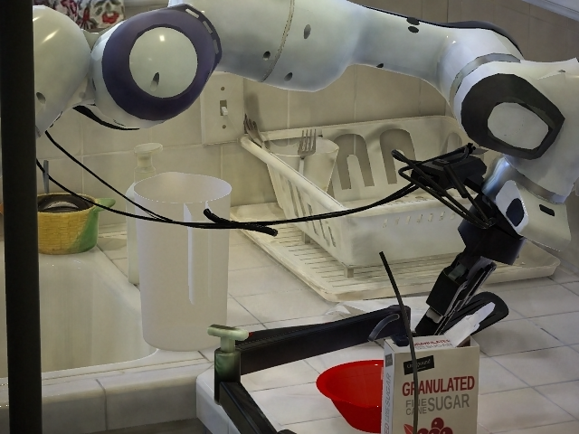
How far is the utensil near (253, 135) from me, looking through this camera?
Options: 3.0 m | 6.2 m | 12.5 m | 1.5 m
3.0 m
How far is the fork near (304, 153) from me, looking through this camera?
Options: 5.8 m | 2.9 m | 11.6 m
2.9 m
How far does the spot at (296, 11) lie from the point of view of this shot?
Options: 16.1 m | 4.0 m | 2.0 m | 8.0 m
2.0 m
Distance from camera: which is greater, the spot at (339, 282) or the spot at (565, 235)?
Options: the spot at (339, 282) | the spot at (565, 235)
the spot at (339, 282)
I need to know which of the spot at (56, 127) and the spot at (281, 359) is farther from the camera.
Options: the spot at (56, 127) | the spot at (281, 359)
the spot at (56, 127)
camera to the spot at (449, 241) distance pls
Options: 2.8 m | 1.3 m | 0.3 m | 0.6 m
2.8 m
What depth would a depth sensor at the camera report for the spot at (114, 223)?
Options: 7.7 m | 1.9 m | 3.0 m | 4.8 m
3.0 m
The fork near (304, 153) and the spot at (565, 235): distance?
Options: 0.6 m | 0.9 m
0.9 m
